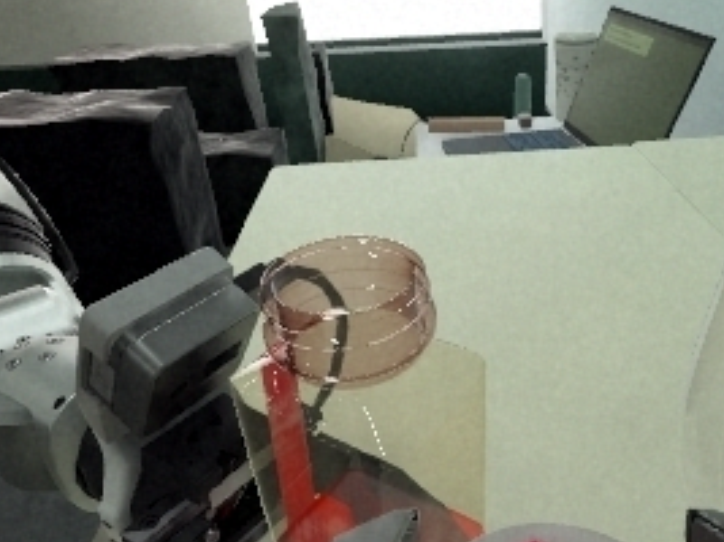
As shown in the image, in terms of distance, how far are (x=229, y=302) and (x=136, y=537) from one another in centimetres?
7.7

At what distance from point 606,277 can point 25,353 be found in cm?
35.4

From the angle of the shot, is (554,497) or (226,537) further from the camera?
(554,497)

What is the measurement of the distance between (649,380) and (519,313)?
104mm

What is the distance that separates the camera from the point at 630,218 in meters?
0.54

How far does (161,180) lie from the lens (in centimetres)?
185.3

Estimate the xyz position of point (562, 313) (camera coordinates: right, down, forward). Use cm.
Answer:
(13.3, 2.8, 42.5)

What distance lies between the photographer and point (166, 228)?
1908mm

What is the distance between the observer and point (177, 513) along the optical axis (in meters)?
0.22

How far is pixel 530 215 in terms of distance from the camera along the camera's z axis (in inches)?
22.43

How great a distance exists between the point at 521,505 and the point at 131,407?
0.17 metres

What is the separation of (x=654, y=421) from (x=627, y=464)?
0.04m

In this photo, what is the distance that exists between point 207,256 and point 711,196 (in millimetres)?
508

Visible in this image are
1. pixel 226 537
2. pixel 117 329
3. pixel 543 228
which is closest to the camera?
pixel 117 329

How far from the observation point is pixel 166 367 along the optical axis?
19.0 cm

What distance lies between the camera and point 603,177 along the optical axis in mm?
632

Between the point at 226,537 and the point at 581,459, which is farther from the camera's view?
the point at 581,459

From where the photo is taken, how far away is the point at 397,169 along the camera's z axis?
70.7 cm

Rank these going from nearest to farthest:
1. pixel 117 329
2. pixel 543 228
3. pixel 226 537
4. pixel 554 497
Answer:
pixel 117 329
pixel 226 537
pixel 554 497
pixel 543 228

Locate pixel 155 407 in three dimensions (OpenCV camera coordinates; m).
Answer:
(-0.058, 0.041, 0.203)

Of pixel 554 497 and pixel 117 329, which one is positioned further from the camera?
pixel 554 497

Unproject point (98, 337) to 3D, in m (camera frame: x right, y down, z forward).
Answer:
(-0.068, 0.018, 0.190)

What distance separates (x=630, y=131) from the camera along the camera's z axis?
1083 millimetres
